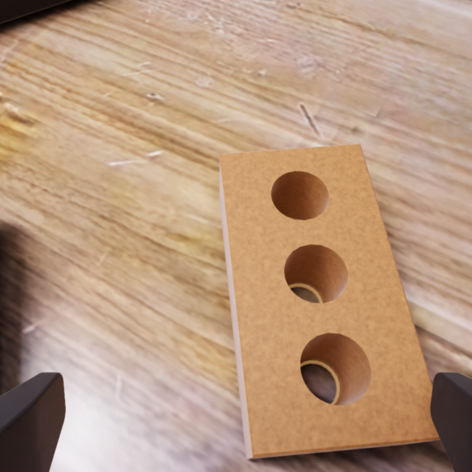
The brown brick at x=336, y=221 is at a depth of 15.2 centimeters.
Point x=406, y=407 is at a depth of 12.4 centimeters.
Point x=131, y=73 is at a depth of 23.4 centimeters.
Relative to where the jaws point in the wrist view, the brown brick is 2.1 centimeters up.
